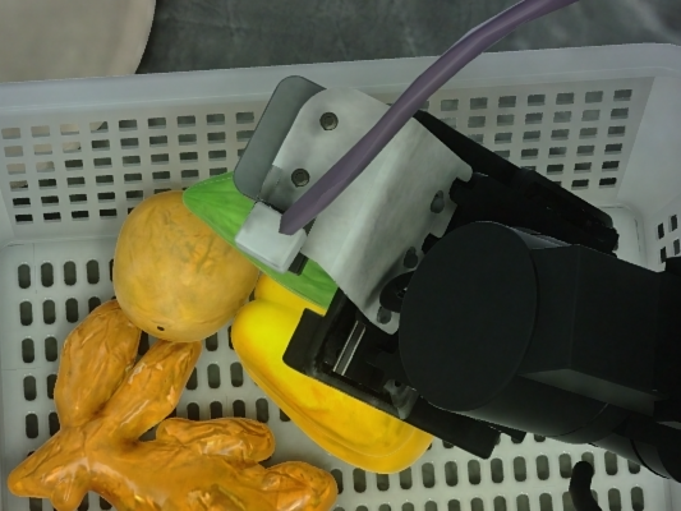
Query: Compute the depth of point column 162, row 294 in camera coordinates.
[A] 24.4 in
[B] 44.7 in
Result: B
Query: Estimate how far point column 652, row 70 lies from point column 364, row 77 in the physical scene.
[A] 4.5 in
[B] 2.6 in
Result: A
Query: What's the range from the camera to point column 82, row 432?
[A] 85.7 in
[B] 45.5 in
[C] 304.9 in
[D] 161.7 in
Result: B
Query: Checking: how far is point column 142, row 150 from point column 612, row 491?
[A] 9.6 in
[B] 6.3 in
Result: A
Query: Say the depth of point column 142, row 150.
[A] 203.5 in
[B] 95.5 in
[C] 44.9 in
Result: C
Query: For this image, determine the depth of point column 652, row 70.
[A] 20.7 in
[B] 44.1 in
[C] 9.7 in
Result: B
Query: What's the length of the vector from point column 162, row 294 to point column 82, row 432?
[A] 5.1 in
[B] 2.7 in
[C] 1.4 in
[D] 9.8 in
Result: B
